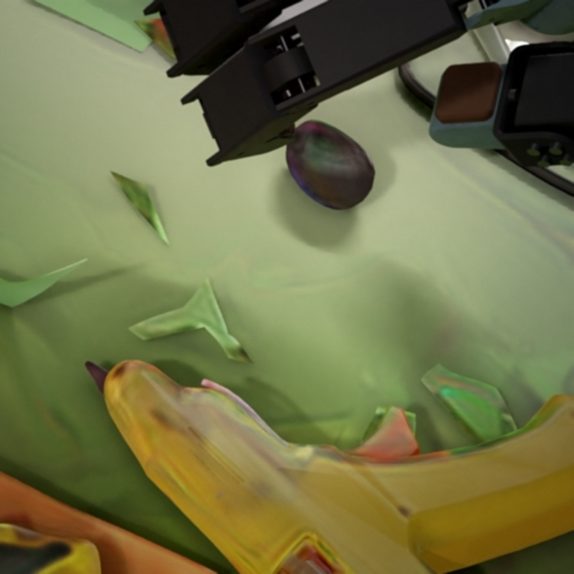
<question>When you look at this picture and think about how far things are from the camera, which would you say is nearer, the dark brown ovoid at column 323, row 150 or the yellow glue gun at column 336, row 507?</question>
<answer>The yellow glue gun.</answer>
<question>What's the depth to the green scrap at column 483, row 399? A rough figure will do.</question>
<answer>About 26 in.</answer>
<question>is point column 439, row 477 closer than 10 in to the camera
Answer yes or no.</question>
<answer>No.</answer>
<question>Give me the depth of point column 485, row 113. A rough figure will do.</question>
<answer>About 26 in.</answer>
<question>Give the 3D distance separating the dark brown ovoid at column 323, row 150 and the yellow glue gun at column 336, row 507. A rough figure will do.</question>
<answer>About 5 in.</answer>
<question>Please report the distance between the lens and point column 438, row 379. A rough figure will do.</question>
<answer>About 26 in.</answer>
